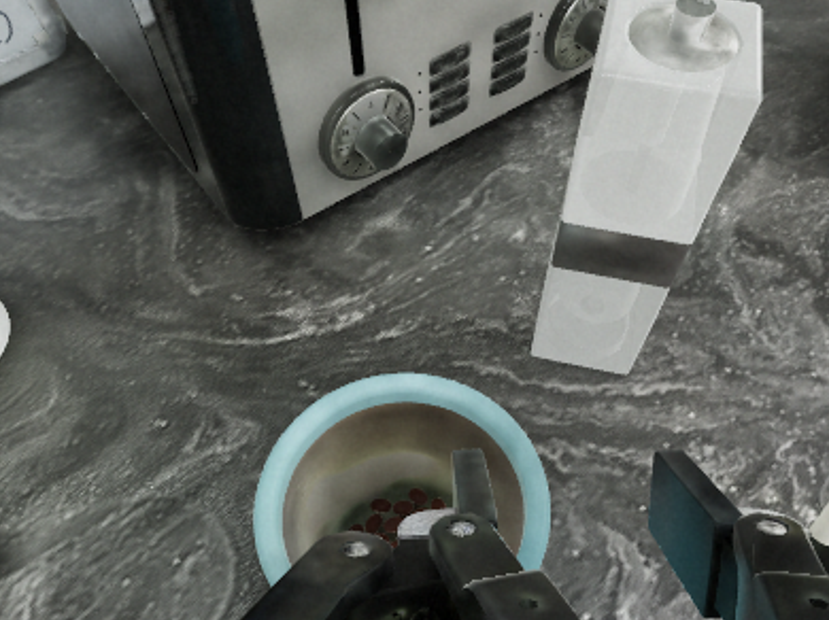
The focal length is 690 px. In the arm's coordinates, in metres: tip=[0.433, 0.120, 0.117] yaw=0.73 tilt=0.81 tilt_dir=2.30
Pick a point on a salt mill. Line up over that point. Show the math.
Salt mill: pixel (653, 122)
Going straight down, the gripper lands at: (548, 520)
Offset right in the picture: about 0.032 m
Offset up in the picture: about 0.102 m
Picture right, in the arm's axes = (cos(yaw), sin(yaw)) = (cos(0.73), sin(0.73)) = (0.745, 0.667)
Picture up, in the arm's axes = (-sin(yaw), cos(yaw)) = (-0.667, 0.745)
Move = offset right * picture right + offset up * picture up = 0.032 * (0.745, 0.667) + 0.102 * (-0.667, 0.745) = (-0.044, 0.097) m
New position = tip + move = (0.433, 0.120) + (-0.044, 0.097) = (0.389, 0.217) m
Distance to move = sqrt((-0.044)^2 + 0.097^2) = 0.107 m
Lined up already (within 0.02 m)? 0.107 >= 0.02, so no
